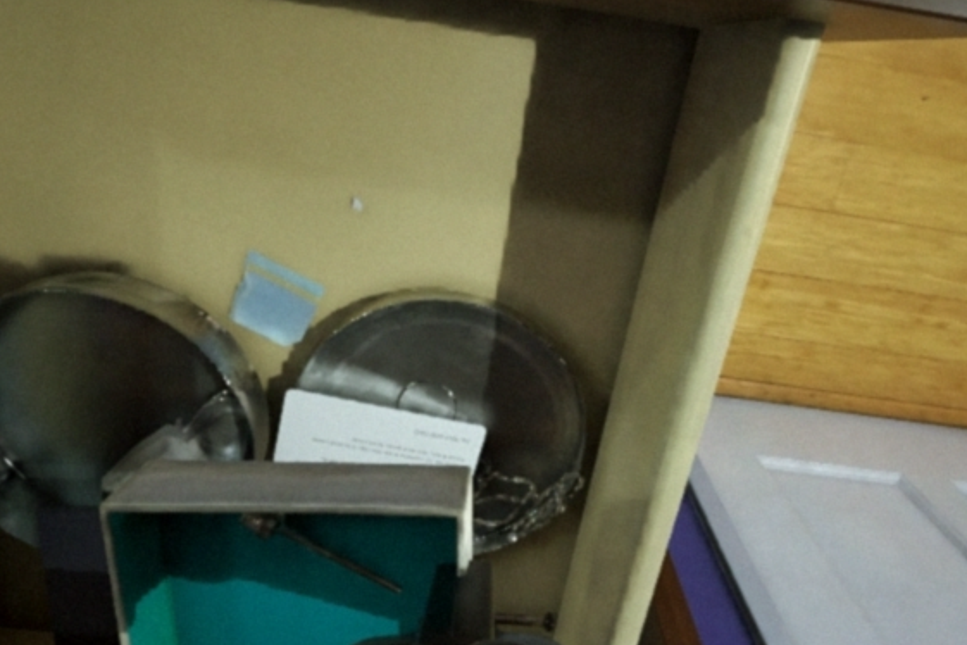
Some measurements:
In the pointing direction, the distance still to close between the jaws and the jewelry at column 567, row 499 is 0.149 m.
To line the gripper up with the jewelry at column 567, row 499, it needs to move 0.039 m to the right.
